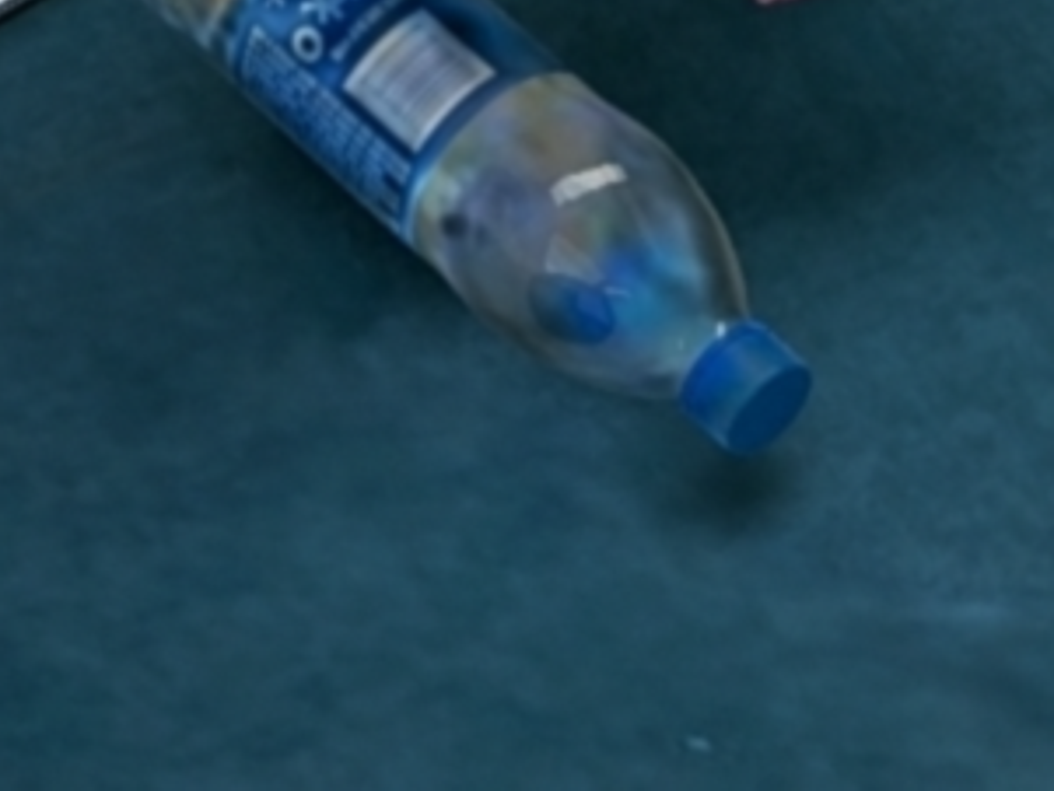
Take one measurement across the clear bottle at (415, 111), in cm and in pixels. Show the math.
Actual size ≈ 6.3 cm
Edges: (347, 187), (505, 14)
Size in pixels = sqrt((505 - 347)^2 + (187 - 14)^2) = 234 px
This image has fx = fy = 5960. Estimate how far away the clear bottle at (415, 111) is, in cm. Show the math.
Distance from the camera = focal length * actual size / size in pixels = 5960 * 6.3 / 234 = 160.5 cm
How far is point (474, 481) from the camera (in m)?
1.556
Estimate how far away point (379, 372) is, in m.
1.581
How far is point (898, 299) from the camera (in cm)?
158.9
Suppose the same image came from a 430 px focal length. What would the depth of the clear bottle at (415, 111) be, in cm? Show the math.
Distance from the camera = focal length * actual size / size in pixels = 430 * 6.3 / 234 = 11.6 cm
